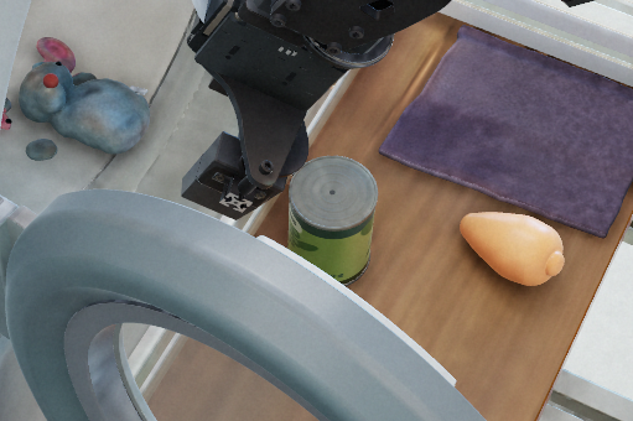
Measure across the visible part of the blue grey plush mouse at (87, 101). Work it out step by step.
True span ≈ 5.9 cm
Edges: (29, 71), (145, 132)
Apparent span = sqrt((145 - 29)^2 + (132 - 71)^2) = 131 px
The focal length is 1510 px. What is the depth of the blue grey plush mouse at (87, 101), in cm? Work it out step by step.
Distance = focal length * true span / apparent span = 1510 * 5.9 / 131 = 68.0 cm
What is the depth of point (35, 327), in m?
0.495
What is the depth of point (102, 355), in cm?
50.7
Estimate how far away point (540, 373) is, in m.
0.741
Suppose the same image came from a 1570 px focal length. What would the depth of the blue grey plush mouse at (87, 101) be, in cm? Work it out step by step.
Distance = focal length * true span / apparent span = 1570 * 5.9 / 131 = 70.7 cm
